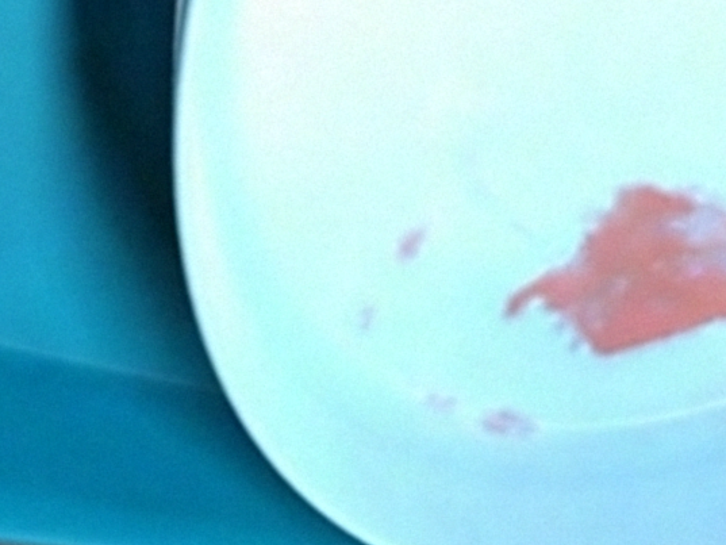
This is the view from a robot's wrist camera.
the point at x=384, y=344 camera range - 0.228 m
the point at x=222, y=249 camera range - 0.199 m
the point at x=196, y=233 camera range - 0.178 m
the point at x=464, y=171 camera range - 0.216 m
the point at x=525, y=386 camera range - 0.245 m
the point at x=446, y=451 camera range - 0.241 m
